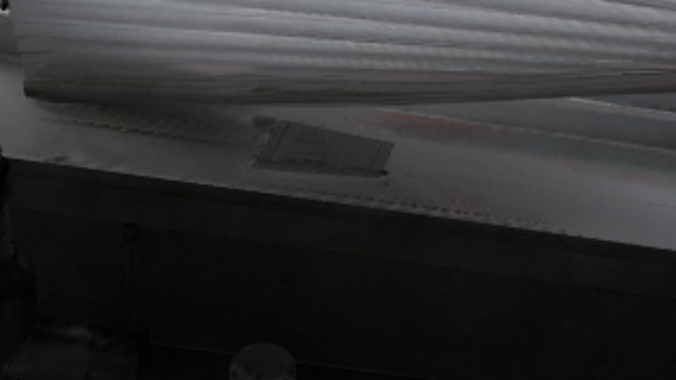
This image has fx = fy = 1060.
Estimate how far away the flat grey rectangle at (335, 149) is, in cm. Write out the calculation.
Real span ≈ 8.1 cm
Edges: (264, 144), (390, 154)
Span in the image = √((390 - 264)² + (154 - 144)²) = 126 px
Depth = focal length × real span / span in the image = 1060 × 8.1 / 126 = 68.1 cm
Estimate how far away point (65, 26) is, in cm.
64.8
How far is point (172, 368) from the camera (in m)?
0.742
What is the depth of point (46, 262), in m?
0.717
